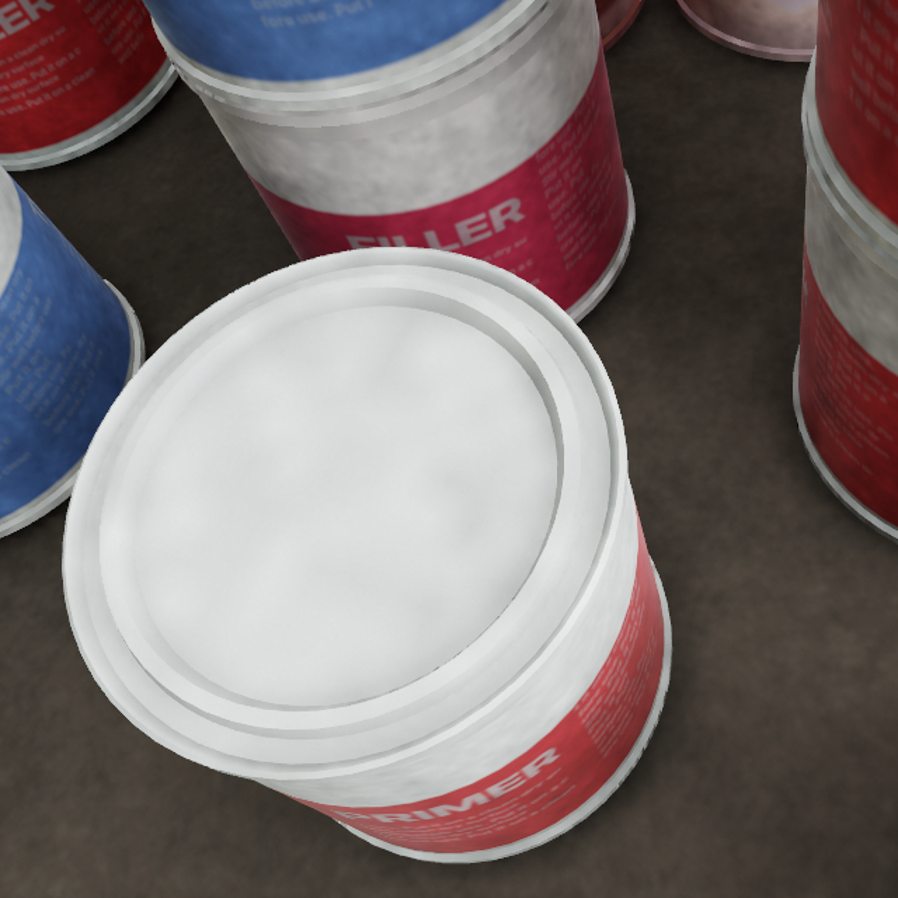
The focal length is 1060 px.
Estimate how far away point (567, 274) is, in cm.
31.1
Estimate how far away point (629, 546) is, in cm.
20.6
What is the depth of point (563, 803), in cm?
24.5
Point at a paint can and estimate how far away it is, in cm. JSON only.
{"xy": [483, 612], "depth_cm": 18.5}
